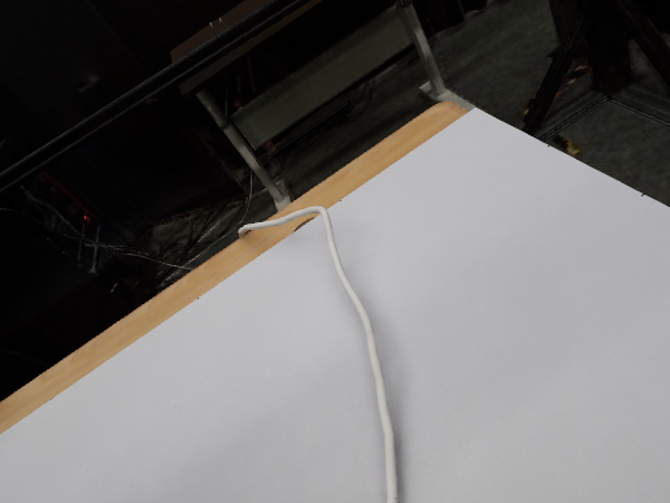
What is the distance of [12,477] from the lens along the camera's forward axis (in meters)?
0.536

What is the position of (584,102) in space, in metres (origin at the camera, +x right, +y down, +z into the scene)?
(0.768, -0.456, 1.482)

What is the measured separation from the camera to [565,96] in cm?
158.1

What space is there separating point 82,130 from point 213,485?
1.071 m

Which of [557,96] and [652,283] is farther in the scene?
[557,96]

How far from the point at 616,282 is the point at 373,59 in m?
1.732

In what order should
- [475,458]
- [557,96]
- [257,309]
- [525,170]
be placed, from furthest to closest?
[557,96] → [257,309] → [525,170] → [475,458]

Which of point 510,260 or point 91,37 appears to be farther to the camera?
point 91,37

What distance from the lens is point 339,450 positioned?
0.358 meters

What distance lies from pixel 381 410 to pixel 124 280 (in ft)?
5.664

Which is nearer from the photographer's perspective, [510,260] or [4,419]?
[510,260]

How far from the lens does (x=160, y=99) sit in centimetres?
189.6

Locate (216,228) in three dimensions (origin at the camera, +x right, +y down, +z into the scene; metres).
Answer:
(-0.492, -0.095, 2.161)

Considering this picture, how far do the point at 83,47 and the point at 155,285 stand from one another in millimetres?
879

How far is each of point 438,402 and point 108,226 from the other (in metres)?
1.976

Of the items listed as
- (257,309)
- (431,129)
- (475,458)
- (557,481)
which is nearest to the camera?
(557,481)

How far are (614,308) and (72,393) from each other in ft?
1.867

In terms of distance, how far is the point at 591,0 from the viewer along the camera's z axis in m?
1.308

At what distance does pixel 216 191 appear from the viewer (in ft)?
7.163

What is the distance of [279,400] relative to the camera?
0.420m

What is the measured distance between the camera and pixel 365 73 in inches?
75.47

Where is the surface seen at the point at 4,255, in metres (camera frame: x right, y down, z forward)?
(-0.967, 0.015, 1.564)

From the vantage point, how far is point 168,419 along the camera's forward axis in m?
0.476
